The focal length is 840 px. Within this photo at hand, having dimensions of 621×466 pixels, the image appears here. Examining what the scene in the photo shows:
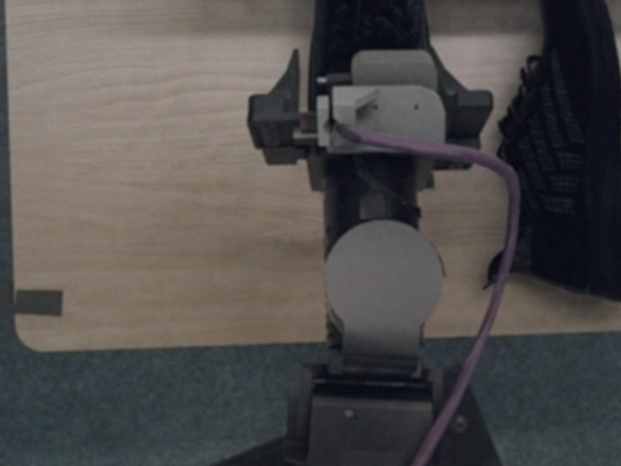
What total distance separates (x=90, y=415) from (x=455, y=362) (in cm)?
57.4

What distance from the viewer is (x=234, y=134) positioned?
710 mm

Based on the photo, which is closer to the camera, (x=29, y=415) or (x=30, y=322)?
(x=30, y=322)

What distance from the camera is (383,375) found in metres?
0.432

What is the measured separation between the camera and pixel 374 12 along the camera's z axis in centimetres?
59.5

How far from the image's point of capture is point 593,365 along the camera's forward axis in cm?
130.1

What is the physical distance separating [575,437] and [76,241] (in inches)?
35.69

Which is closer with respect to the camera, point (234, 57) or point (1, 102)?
point (234, 57)

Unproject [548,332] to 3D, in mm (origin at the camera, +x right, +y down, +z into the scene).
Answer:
(200, 84, 695)

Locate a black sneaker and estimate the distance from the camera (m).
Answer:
(589,249), 0.615 m

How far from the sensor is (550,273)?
2.112 feet

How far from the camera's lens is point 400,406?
457 millimetres

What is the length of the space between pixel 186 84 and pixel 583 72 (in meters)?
0.320

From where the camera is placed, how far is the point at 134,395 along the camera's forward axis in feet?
4.391

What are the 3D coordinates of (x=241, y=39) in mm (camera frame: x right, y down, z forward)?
(-56, -160, 712)

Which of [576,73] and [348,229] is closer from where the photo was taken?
[348,229]

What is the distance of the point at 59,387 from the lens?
1.345 meters

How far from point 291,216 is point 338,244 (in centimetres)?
30.6
